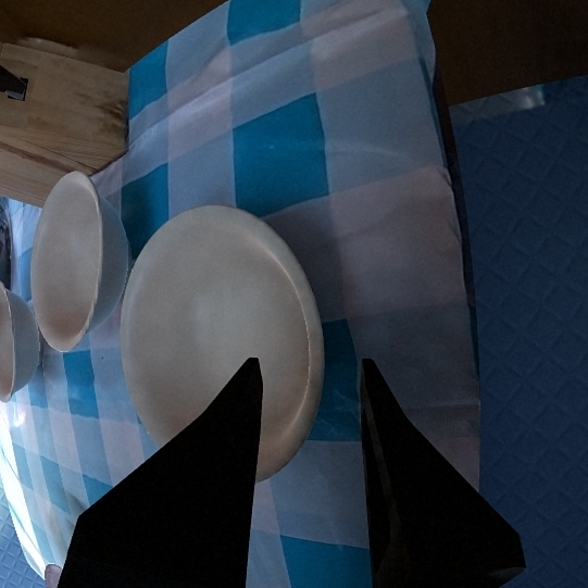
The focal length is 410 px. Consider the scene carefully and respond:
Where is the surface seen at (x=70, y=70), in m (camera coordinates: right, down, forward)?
(-0.165, -0.157, 0.235)

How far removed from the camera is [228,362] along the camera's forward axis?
7.86 inches

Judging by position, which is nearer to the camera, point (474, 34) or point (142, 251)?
point (142, 251)

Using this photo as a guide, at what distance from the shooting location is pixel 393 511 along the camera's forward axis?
66mm

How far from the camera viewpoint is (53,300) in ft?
0.88

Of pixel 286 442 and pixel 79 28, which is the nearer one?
pixel 286 442

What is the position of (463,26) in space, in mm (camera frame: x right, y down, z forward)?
(129, -210, 255)

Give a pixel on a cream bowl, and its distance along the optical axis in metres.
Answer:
(84, 264), 0.279 metres

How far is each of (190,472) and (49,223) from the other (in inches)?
10.28

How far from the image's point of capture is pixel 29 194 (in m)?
0.31

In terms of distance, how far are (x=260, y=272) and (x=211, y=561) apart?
12.7 centimetres

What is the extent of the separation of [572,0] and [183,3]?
11.33 inches

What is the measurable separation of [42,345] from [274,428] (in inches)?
11.44

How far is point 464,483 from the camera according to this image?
0.217 feet

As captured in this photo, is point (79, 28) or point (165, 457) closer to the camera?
point (165, 457)

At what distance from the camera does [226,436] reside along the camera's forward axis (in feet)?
0.29

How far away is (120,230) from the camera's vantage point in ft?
0.76

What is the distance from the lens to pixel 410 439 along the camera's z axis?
81mm
